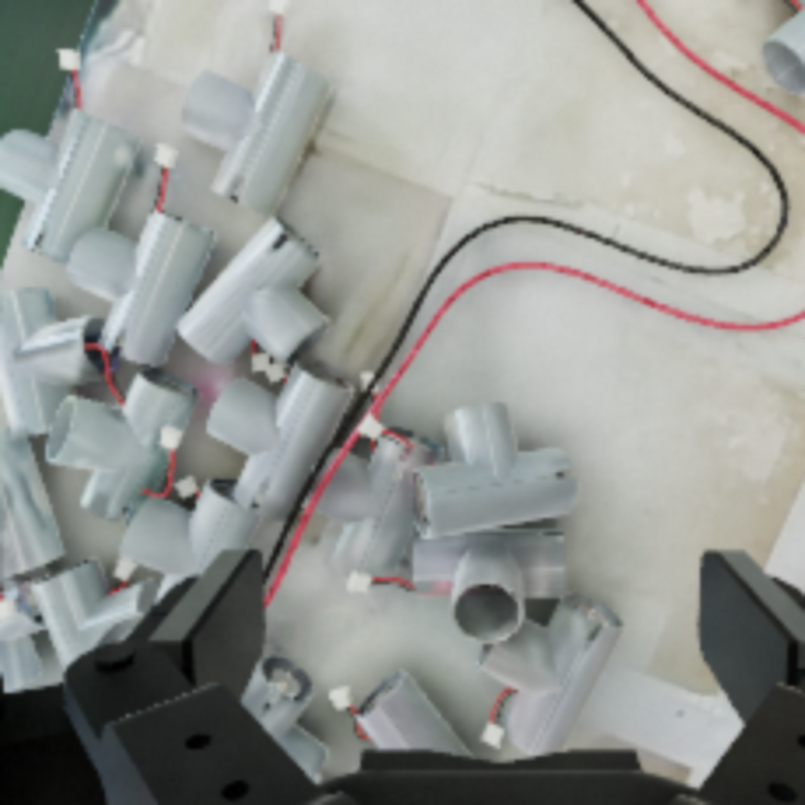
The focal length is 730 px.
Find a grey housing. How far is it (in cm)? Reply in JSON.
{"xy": [159, 295], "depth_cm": 35.6}
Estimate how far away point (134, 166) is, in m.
0.39
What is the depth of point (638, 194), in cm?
36.5
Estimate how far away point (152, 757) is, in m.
0.07
